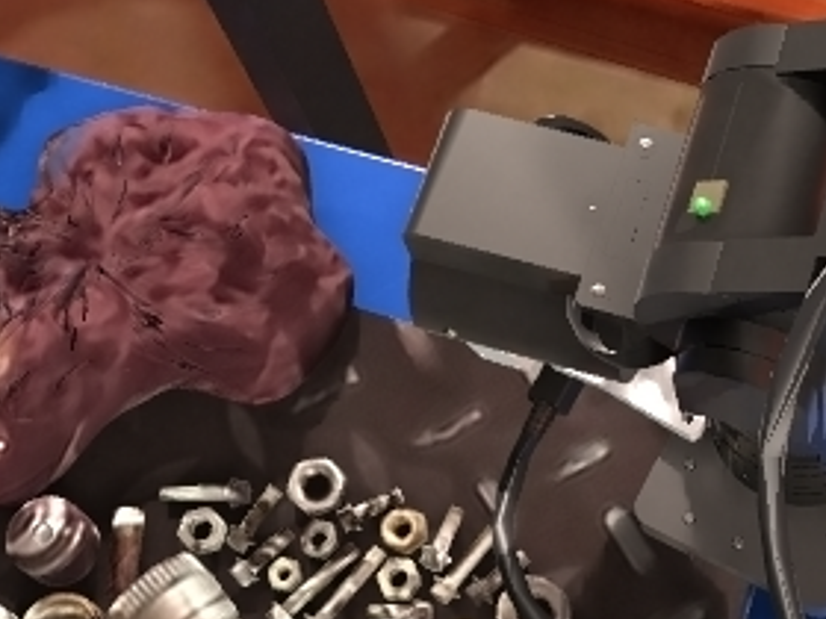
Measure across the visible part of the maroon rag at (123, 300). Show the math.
Real span ≈ 9.8 cm
Opposite edges: (55, 132), (160, 391)
Span in pixels = √((160 - 55)² + (391 - 132)²) = 279 px
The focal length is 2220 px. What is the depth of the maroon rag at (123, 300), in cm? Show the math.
Depth = focal length × real span / span in pixels = 2220 × 9.8 / 279 = 78.0 cm
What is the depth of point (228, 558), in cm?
75.0
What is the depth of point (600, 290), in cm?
53.7
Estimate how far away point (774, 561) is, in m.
0.460
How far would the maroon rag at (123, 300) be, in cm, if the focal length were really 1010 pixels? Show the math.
Depth = focal length × real span / span in pixels = 1010 × 9.8 / 279 = 35.5 cm
